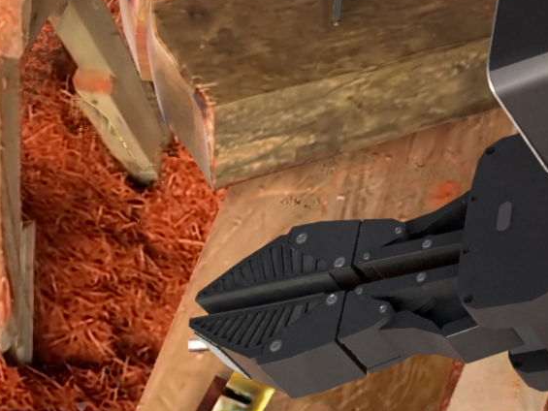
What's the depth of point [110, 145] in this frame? Roughly 1.76 m.
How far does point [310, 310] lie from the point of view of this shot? Roughly 0.55 m.
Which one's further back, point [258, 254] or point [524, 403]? Point [524, 403].
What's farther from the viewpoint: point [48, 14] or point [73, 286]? Point [73, 286].
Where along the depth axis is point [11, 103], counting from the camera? Roughly 1.37 m.
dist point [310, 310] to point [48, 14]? Roughly 0.88 m.
